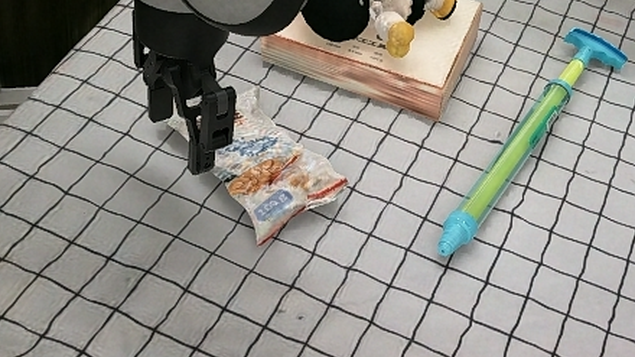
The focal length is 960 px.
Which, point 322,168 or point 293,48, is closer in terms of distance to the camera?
point 322,168

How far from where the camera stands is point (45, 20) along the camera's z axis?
1.74 m

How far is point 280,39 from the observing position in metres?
1.02

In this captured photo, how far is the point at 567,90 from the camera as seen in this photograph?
1.04m

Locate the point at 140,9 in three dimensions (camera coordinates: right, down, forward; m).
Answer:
(-0.134, -0.128, 0.734)

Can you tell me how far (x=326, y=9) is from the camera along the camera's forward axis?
0.98 m

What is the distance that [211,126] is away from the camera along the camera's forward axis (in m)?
0.76

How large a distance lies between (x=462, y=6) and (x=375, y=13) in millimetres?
143

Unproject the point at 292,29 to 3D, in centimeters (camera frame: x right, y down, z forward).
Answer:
(-2.7, -16.0, 103.4)

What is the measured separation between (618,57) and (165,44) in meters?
0.60

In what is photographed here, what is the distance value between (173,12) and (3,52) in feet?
3.78

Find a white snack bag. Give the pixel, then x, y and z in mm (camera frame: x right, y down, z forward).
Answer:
(250, 177), at (-62, -1, 888)

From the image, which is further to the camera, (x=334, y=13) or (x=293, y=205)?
(x=334, y=13)

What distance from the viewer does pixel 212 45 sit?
29.60 inches

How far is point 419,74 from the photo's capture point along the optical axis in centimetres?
99.6

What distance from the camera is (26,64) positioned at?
1796 millimetres

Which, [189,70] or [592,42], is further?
[592,42]

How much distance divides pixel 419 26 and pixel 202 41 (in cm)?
37.5
